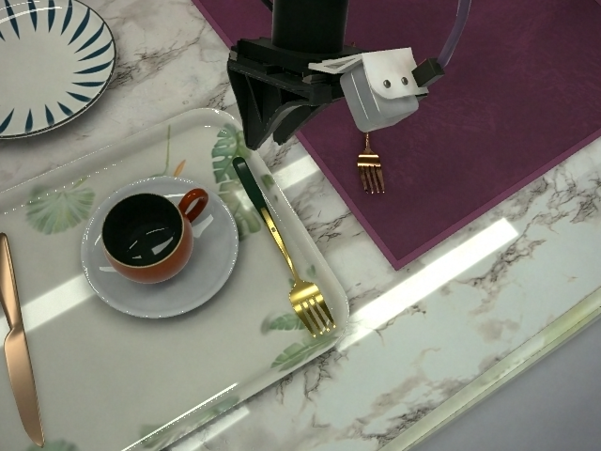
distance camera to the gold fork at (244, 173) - 22.3 in
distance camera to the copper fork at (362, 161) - 23.2 in
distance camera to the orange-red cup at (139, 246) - 20.4 in
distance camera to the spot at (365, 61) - 12.9 in
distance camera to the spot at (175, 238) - 20.6 in
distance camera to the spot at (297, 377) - 19.6 in
